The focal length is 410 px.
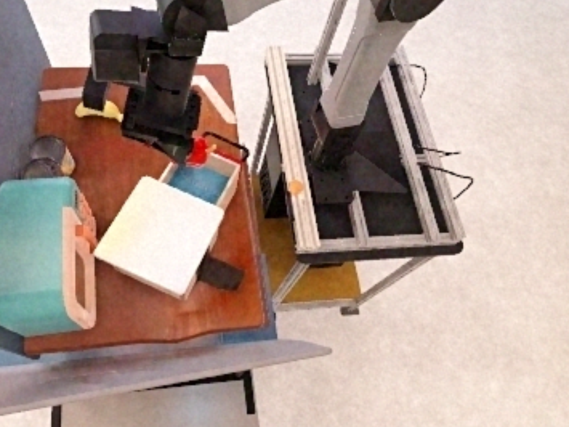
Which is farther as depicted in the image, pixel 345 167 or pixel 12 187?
pixel 345 167

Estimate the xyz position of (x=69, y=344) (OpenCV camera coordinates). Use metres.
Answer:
(-0.345, 0.210, 0.598)

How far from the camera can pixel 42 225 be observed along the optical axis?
528 mm

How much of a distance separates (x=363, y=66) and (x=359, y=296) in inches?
31.59

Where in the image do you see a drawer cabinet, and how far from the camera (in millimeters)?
[177,235], 615 millimeters

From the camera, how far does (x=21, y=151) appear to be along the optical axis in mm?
688

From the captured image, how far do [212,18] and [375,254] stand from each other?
0.537 m

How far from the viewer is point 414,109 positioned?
959 millimetres

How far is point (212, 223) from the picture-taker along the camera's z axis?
0.636 m

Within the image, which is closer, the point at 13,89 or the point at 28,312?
the point at 28,312

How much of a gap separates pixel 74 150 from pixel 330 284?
825 mm

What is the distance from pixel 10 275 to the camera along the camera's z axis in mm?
489

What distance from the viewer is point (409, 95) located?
98.6 cm

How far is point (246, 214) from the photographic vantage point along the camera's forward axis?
2.522 ft

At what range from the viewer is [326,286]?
1.266 m

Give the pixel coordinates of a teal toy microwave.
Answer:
(28, 283)

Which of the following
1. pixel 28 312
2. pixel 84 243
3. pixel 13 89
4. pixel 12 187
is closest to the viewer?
pixel 28 312

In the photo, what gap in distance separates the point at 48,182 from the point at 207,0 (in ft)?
1.149

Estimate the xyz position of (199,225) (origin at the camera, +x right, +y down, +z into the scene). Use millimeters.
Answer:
(-136, 21, 630)
